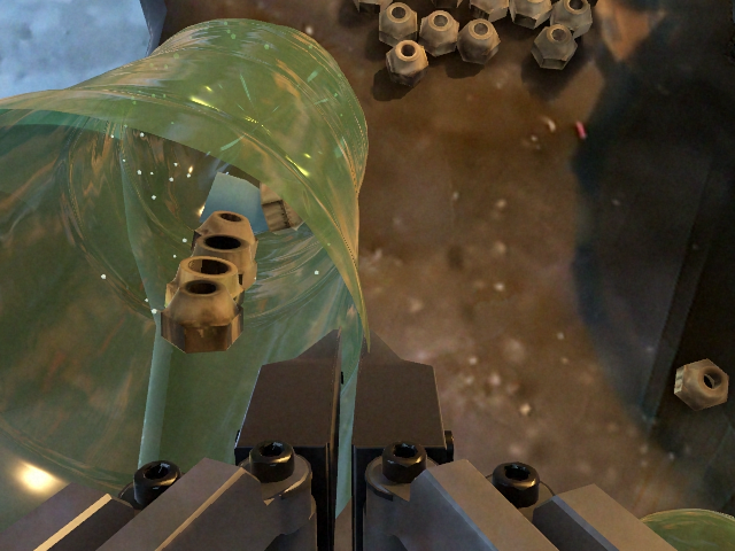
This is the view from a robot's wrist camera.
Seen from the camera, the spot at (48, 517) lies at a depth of 2.7 in.
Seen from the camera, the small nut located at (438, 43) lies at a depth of 15.0 in.
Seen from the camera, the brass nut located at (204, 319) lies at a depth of 9.3 in.
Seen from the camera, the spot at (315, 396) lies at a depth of 4.2 in.
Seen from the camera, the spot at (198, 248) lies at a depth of 11.0 in.
